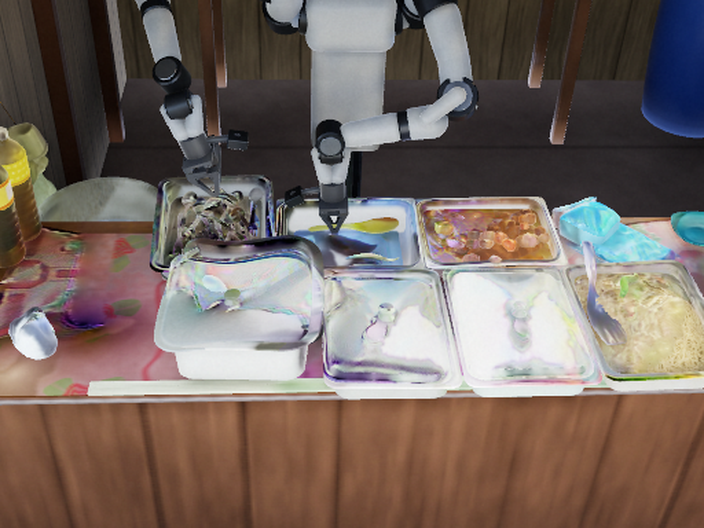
How far away does the rectangular food tray at (432, 392) sit from the point where this was shot? (Unit: meters)
=> 1.81 m.
What is the true 3D distance from the rectangular food tray at (432, 392) to the noodle tray at (622, 385)? (Unit: meters)
=> 0.37 m.
From the viewpoint of this shot, is the yellow-green spoon at (374, 226) under 4 m away? (yes/no)
=> Yes.
Compute the depth of the noodle tray at (622, 385) in camera coordinates. (Unit: meters)
=> 1.84 m.
The surface at (264, 227) — depth? (Unit: meters)
=> 2.22 m.
